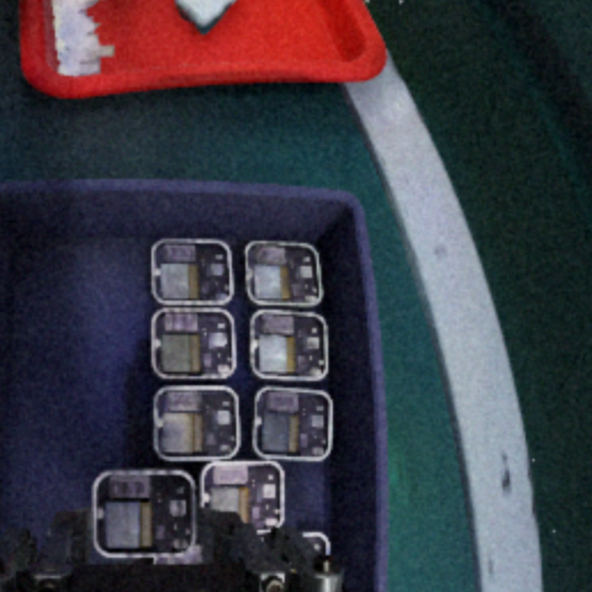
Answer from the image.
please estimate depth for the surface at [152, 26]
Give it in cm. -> 34.2 centimeters
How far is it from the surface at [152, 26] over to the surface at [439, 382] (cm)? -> 30.9 centimeters
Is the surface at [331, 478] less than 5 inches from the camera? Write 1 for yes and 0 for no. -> 0
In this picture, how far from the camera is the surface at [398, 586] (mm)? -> 281 millimeters
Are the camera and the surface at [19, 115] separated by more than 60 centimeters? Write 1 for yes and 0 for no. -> 0
